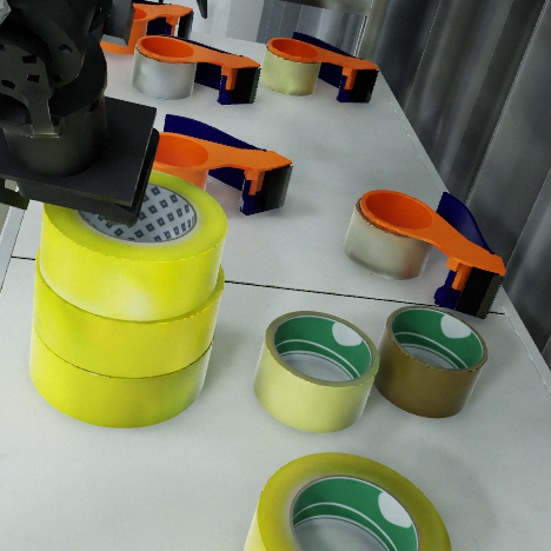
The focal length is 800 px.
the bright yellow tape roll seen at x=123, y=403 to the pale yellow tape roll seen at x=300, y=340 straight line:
16.8 centimetres
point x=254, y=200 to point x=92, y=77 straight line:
46.8 centimetres
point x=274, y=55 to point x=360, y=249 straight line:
45.1 centimetres
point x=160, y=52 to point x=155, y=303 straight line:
67.0 centimetres
